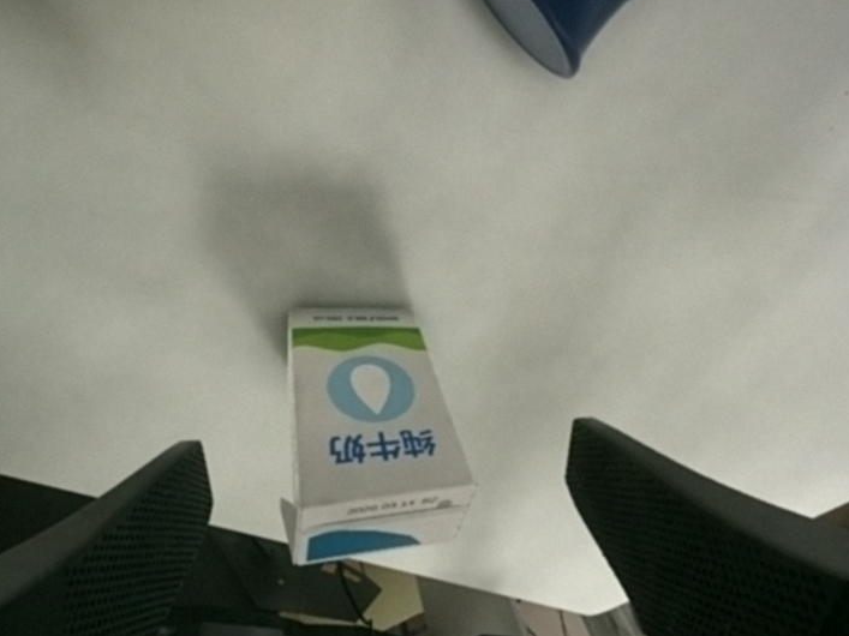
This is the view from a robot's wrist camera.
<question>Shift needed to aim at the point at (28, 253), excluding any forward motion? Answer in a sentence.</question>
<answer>Aiming the tool tip at the point at (28, 253) without moving forward requires 13.7 cm to the left and 4.2 cm up.</answer>
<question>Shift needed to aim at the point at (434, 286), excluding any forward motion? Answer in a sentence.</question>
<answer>Aiming the tool tip at the point at (434, 286) without moving forward requires 2.7 cm to the right and 1.8 cm up.</answer>
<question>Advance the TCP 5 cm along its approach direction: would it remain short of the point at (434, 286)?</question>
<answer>Yes</answer>
